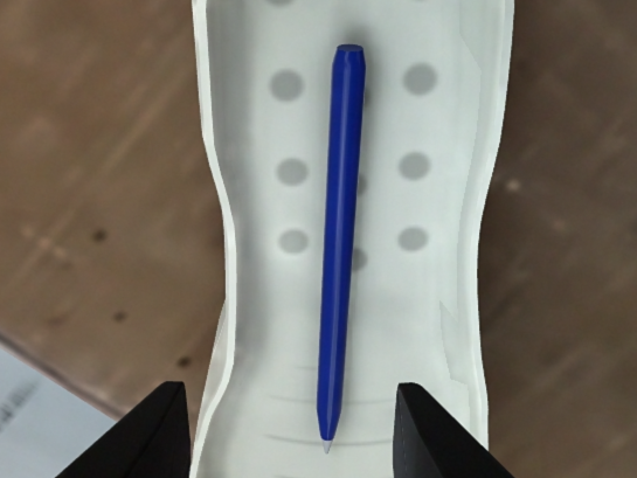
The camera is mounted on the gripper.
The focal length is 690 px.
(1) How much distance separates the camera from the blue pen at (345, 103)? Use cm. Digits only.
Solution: 15.6
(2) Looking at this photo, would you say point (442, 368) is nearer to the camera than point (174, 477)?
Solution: No
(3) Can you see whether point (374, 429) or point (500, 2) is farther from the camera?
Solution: point (374, 429)
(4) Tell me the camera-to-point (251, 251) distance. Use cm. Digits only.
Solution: 18.2
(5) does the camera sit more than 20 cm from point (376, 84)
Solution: No
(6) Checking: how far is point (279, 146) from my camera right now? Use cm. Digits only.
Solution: 16.9
